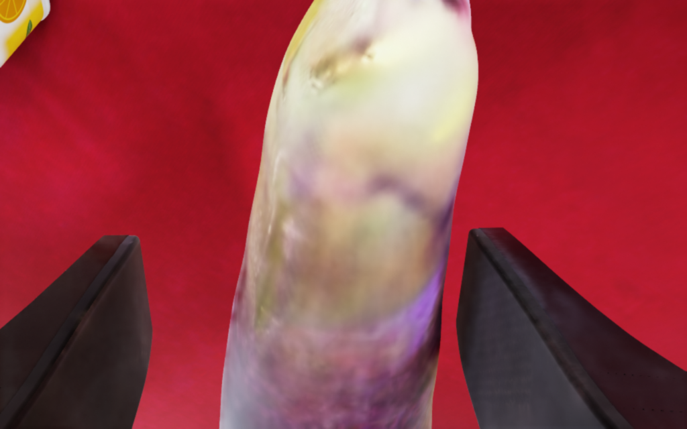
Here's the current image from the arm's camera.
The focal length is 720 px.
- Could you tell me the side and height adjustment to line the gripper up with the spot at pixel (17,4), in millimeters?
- Left: 83 mm, up: 15 mm.
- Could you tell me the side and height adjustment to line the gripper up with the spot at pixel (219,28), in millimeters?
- Left: 26 mm, up: 4 mm.
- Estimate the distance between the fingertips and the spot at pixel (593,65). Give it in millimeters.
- 134 mm.
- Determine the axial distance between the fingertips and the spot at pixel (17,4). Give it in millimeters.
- 119 mm.
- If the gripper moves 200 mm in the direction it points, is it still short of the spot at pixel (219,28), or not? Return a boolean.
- False
